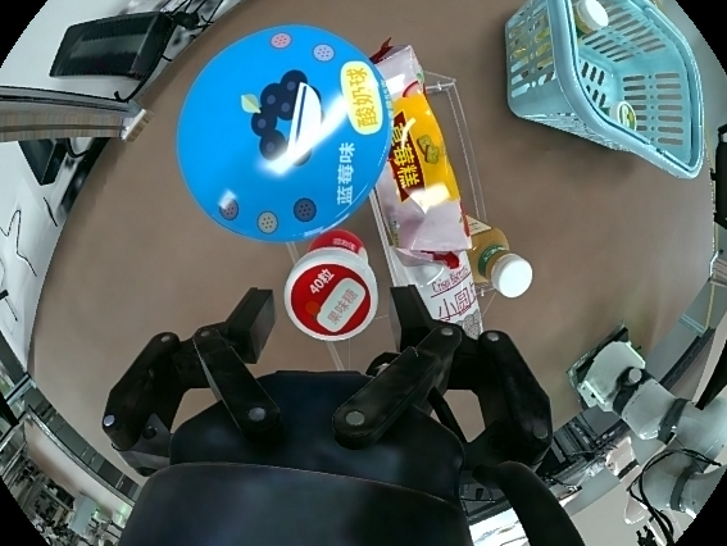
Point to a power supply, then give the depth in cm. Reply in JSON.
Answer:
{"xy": [130, 57], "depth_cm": 23.7}

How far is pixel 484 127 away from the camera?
34.2 centimetres

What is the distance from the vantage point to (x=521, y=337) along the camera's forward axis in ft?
1.544

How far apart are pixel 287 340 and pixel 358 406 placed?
0.407 meters

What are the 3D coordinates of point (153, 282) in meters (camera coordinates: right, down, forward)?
(-0.366, 0.017, 0.405)

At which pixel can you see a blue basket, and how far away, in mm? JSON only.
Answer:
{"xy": [567, 60], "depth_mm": 154}

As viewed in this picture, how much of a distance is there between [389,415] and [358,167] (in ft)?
0.296

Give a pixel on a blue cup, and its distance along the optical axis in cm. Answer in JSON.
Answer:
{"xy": [291, 112], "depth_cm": 9.8}

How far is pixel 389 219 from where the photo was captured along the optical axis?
224 millimetres

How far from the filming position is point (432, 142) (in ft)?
0.602

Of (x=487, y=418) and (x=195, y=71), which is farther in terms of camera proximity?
(x=195, y=71)

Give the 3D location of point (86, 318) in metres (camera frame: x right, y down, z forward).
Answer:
(-0.630, 0.105, 0.427)

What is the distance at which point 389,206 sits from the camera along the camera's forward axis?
21.4 centimetres

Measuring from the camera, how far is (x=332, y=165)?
0.353 ft

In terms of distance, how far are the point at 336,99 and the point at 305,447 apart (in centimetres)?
11.8

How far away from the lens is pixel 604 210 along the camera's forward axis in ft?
1.271

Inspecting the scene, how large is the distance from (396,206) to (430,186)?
2.9 centimetres

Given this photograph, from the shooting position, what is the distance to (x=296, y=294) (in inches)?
6.26

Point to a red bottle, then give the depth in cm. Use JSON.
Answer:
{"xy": [322, 296], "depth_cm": 16.0}

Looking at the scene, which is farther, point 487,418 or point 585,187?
point 585,187

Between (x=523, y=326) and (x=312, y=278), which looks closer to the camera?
(x=312, y=278)
